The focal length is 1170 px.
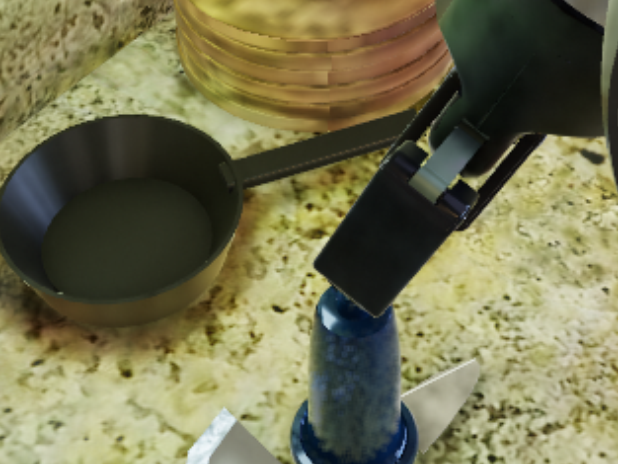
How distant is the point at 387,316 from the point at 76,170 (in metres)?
0.284

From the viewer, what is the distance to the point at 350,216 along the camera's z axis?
344 millimetres

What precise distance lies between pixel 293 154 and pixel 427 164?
1.197 ft

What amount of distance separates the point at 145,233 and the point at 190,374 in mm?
103

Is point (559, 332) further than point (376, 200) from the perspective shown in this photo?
Yes

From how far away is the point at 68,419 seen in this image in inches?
24.56

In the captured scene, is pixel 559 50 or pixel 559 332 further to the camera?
pixel 559 332

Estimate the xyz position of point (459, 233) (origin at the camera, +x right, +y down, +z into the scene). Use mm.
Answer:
(89, 1, 701)

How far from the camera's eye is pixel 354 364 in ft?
1.681

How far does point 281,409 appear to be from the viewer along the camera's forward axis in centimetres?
62.5

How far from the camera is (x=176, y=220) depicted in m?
0.707

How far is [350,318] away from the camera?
19.96 inches

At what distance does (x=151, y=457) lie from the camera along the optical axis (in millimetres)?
608

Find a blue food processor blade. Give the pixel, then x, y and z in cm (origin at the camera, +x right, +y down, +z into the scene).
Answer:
(374, 419), at (3.0, 8.7, 54.5)

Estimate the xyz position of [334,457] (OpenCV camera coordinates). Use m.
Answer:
(0.012, 0.109, 0.572)

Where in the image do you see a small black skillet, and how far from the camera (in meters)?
(87, 222), 0.707 meters

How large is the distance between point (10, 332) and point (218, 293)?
12.1 centimetres

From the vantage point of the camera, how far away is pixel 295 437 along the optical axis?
1.945ft

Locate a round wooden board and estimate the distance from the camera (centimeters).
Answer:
(293, 77), 72.3 centimeters

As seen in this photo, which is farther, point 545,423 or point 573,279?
point 573,279
